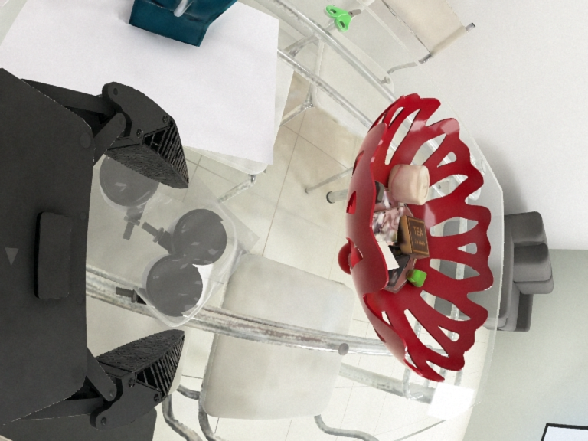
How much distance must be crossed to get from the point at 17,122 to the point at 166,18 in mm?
236

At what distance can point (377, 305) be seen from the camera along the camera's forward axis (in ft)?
0.994

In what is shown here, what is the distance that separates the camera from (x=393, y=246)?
332 millimetres

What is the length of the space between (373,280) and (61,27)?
347 millimetres

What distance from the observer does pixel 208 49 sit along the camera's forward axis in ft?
0.829

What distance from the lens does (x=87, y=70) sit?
0.179 m

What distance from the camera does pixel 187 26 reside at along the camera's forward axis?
218 millimetres

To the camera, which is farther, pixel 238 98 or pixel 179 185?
pixel 238 98

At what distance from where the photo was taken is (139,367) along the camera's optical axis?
0.344 feet

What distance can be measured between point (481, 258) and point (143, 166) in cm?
44.5

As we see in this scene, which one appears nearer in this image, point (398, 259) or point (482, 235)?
point (398, 259)

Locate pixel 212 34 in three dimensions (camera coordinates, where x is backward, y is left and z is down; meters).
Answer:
(-0.256, 0.087, -0.199)

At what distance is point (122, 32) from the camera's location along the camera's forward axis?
198 mm

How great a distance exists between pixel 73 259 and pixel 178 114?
0.666 ft

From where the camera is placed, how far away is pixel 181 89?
233 millimetres

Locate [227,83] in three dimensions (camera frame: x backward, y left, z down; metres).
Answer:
(-0.263, 0.068, -0.139)

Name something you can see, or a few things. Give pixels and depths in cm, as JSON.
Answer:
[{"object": "chair", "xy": [428, 23], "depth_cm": 78.7}, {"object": "green scissors", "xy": [340, 15], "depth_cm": 39.0}, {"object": "small white cylinder", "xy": [403, 185], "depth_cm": 34.0}, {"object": "red basket", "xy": [360, 195], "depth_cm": 20.4}, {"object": "small brown box", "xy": [406, 233], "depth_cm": 33.5}]

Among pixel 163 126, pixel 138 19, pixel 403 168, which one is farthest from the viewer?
pixel 403 168
